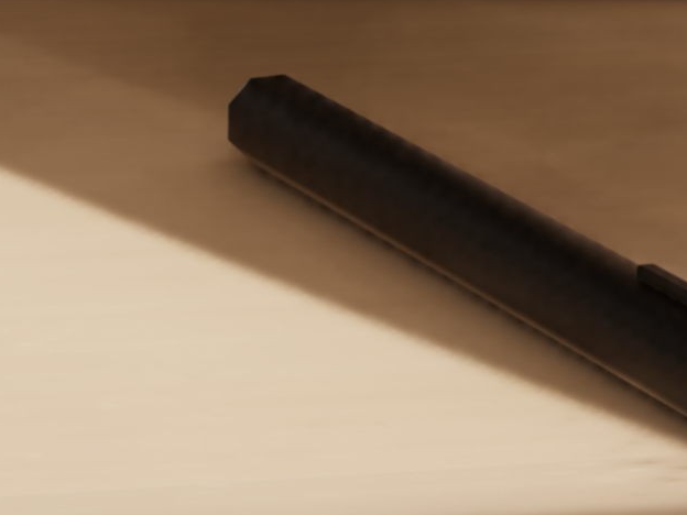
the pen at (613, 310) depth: 590mm.
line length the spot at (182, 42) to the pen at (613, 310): 195mm.
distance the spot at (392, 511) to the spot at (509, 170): 151mm.
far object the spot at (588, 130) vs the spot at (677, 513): The spot at (588, 130).
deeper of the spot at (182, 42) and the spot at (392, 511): The spot at (182, 42).
